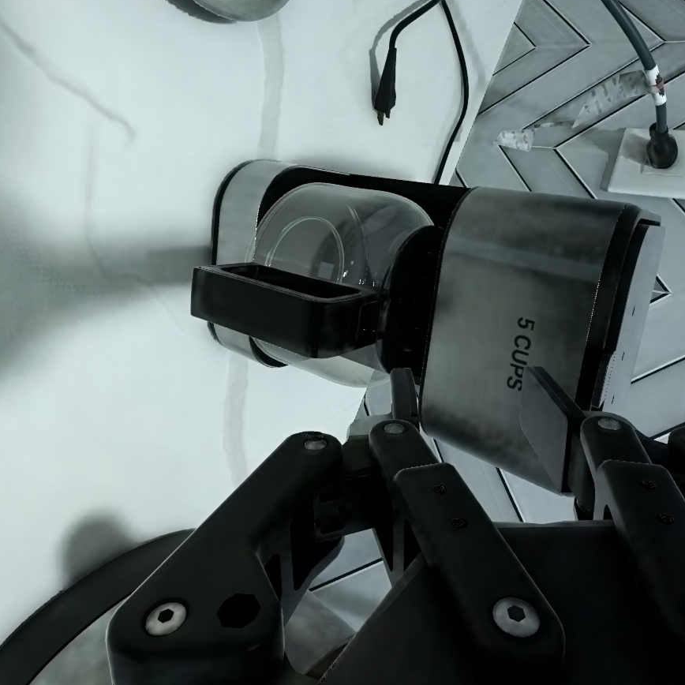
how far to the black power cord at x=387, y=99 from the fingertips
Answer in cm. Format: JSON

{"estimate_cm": 34.1}

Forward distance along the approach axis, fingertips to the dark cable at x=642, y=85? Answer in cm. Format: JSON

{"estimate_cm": 30.6}

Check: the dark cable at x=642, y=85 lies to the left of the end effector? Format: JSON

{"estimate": false}

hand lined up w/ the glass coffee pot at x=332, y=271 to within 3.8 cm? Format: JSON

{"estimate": false}

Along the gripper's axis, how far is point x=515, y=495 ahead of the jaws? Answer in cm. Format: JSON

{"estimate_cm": 23.7}

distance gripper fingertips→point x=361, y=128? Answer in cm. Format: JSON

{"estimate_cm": 33.6}

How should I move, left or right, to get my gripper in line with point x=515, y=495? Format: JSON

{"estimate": "right"}

